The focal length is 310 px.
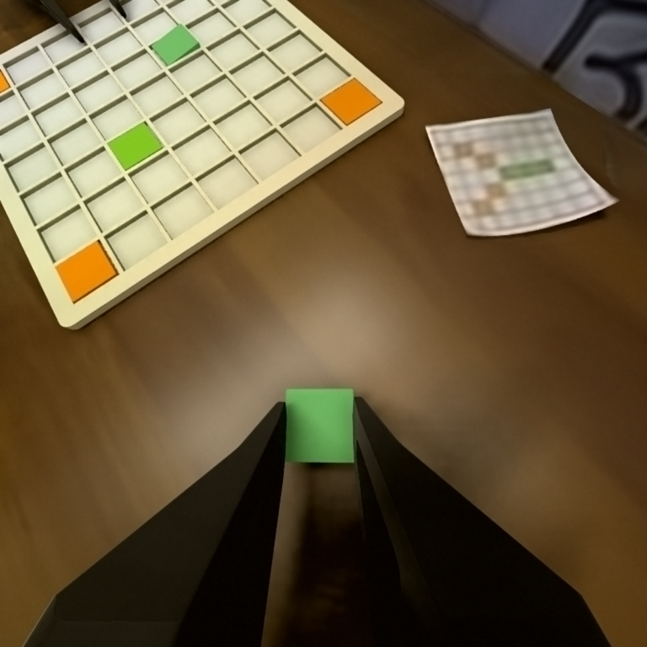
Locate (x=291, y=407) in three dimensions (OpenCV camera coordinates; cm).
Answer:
(-1.2, 3.2, 11.6)

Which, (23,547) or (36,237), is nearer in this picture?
(23,547)

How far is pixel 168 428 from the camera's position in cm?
14.3

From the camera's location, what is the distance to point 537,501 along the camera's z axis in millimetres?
124

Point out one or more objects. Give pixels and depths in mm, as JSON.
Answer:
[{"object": "green square tile", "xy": [323, 438], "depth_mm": 112}, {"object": "pattern card", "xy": [496, 167], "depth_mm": 168}, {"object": "white grid board", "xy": [56, 119], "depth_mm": 201}, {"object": "orange square tile", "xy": [88, 260], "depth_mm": 165}]

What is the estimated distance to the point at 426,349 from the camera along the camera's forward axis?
0.473 ft

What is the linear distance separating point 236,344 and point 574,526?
0.162m

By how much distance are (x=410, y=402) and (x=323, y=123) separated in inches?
6.59

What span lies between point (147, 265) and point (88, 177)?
8.0 cm

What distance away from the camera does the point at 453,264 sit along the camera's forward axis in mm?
155

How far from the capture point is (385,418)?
0.449 feet

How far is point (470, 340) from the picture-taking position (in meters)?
0.144

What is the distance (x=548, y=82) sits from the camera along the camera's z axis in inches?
7.22

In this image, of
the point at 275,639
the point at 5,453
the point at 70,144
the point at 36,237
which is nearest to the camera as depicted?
the point at 275,639

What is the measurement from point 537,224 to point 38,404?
0.866 ft

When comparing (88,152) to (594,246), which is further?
(88,152)

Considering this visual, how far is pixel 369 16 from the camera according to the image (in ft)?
0.691

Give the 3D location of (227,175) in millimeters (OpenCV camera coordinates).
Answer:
(-56, -86, 178)
